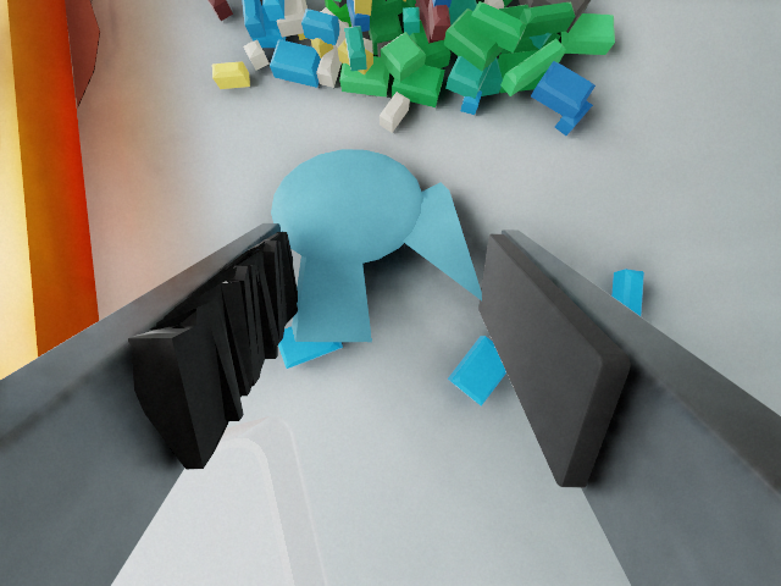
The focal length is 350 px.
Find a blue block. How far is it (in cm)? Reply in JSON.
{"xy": [550, 90], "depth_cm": 8.9}
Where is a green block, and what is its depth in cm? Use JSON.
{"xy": [527, 75], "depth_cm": 9.0}
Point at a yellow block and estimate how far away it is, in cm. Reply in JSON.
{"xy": [230, 70], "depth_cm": 9.4}
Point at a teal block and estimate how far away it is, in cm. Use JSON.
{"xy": [470, 81], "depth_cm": 8.9}
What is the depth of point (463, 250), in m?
0.085
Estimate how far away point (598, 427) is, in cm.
3.8
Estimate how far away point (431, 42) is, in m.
0.094
